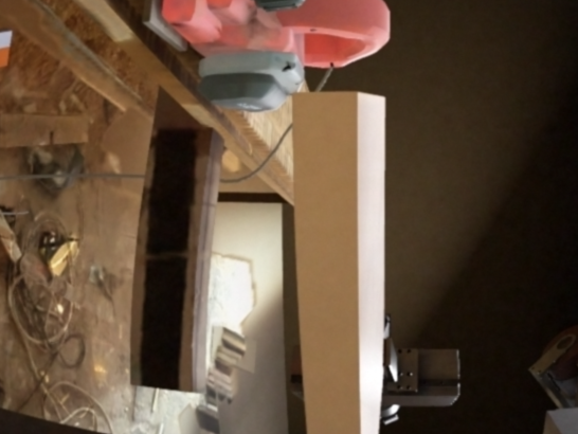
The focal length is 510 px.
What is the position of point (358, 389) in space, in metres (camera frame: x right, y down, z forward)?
(0.021, 0.055, 0.158)

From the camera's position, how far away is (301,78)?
1.387 feet

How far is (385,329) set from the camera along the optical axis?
0.454 metres

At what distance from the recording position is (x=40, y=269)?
1354mm

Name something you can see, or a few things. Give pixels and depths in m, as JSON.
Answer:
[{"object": "red electric planer", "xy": [272, 35], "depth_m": 0.359}, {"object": "long wooden beam", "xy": [179, 245], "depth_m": 0.513}, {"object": "small light-brown board", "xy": [329, 128], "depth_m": 0.141}, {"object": "short brown wood offcut", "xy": [59, 126], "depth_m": 1.458}]

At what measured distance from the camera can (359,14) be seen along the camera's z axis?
37.1cm

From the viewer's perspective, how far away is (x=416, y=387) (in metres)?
0.414

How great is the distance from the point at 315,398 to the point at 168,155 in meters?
0.413

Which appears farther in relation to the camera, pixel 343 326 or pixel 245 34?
pixel 245 34

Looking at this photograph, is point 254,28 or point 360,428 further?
point 254,28

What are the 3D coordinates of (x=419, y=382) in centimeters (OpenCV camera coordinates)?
(11.1, 14.7, 42.6)

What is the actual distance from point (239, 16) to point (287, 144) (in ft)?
1.390

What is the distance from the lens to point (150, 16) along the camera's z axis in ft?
0.969

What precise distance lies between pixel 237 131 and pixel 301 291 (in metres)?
0.441

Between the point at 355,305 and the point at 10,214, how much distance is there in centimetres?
137.5

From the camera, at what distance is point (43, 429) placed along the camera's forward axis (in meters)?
0.464

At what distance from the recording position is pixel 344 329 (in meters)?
0.154
